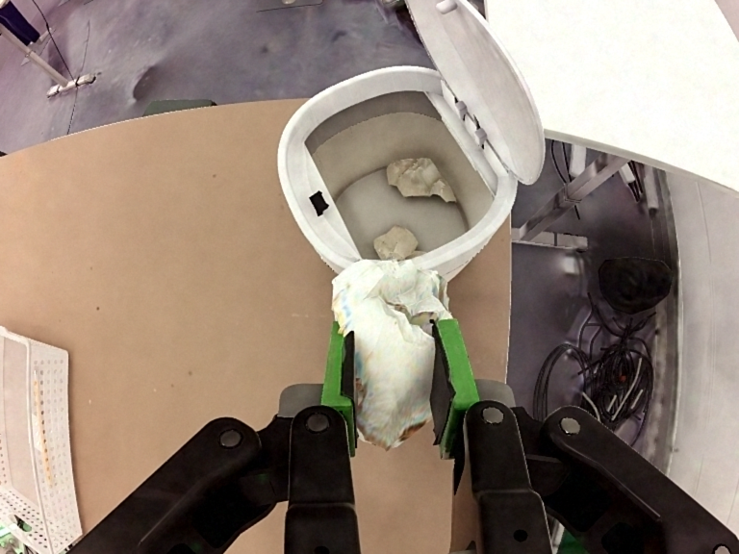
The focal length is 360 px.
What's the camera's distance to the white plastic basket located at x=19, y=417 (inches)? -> It's roughly 13.0 inches from the lens.
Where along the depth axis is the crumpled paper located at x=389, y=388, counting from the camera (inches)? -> It's roughly 4.0 inches from the lens.
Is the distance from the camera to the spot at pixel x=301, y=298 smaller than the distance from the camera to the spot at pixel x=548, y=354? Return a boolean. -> true
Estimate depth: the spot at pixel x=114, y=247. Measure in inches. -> I'd say 14.1 inches.
